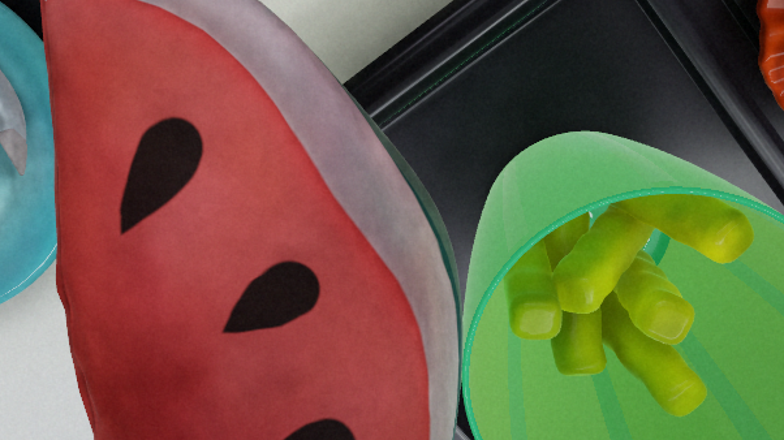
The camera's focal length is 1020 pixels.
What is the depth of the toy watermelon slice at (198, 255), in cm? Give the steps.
Physical span ≈ 5.2 cm
Edge pixels: (56, 264), (450, 240)
Apparent span = √((450 − 56)² + (264 − 240)²) = 395 px
Distance = focal length × physical span / apparent span = 1020 × 5.2 / 395 = 13.4 cm
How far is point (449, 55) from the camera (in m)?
0.236
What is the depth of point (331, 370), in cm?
12.7
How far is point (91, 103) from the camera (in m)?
0.124
